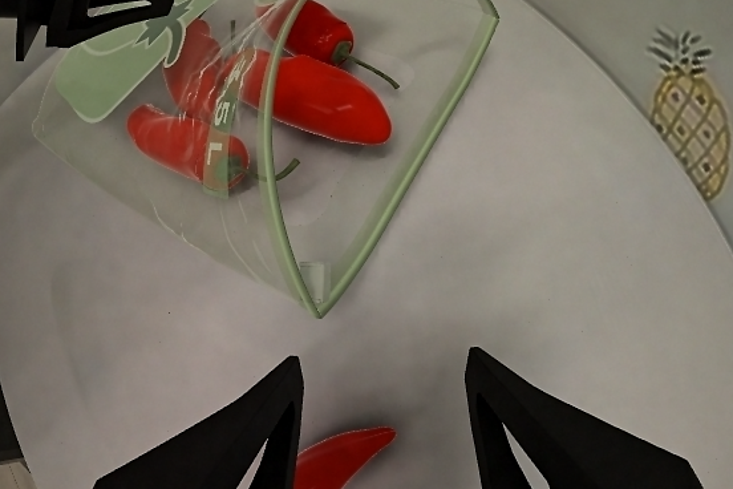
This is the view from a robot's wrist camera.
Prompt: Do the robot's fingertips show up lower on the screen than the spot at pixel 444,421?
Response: no

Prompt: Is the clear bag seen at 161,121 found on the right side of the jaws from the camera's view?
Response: no

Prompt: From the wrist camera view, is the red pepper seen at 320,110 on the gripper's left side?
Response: yes

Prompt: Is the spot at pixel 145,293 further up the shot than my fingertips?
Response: yes

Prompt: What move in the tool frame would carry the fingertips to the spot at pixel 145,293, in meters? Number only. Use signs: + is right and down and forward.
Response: -0.150, 0.023, 0.082

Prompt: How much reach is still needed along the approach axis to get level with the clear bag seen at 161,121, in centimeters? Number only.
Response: 9.5

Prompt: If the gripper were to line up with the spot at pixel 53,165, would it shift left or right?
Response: left

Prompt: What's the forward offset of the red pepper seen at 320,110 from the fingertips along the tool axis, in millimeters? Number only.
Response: 113

